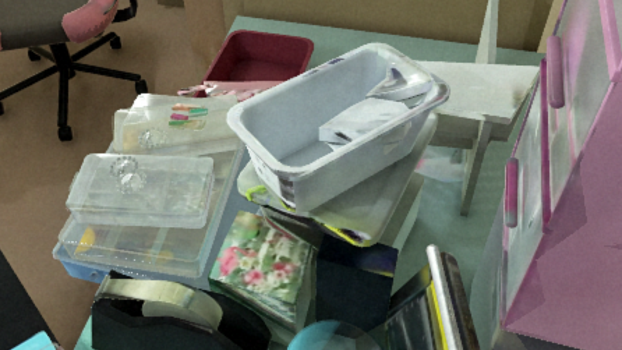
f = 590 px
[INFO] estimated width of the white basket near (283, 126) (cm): 13.0
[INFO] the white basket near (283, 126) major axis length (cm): 20.9
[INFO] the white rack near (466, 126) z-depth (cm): 76.2
